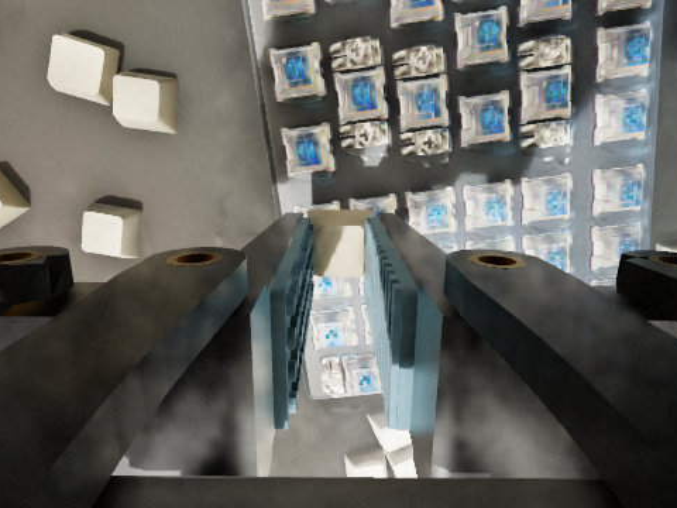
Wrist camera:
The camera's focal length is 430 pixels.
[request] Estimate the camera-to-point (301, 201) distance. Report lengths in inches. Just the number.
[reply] 5.8
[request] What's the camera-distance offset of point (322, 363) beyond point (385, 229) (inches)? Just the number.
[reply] 2.6
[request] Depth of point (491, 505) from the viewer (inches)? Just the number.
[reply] 0.8
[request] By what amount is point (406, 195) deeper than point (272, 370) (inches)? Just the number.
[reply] 3.4
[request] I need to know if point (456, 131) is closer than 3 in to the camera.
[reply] No.
